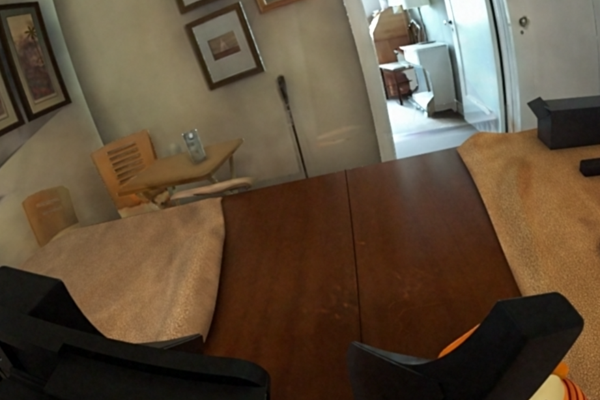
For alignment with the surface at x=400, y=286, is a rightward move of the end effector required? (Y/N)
Y
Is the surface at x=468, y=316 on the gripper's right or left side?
My answer: right.
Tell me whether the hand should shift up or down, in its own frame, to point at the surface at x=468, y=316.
You'd move down.
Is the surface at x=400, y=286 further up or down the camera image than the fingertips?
The surface at x=400, y=286 is further up in the camera image.
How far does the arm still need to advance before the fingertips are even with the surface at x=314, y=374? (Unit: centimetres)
Estimated 5 centimetres.
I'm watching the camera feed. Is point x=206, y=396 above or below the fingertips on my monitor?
In the photo, point x=206, y=396 is below the fingertips.
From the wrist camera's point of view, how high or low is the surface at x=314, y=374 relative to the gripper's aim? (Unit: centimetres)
Approximately 10 centimetres down.
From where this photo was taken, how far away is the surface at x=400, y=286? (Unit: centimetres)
Approximately 30 centimetres.
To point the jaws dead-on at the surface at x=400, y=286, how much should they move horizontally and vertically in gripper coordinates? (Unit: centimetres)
Go 12 centimetres right and 8 centimetres down.
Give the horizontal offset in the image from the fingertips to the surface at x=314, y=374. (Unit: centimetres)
It comes to 3 centimetres right.
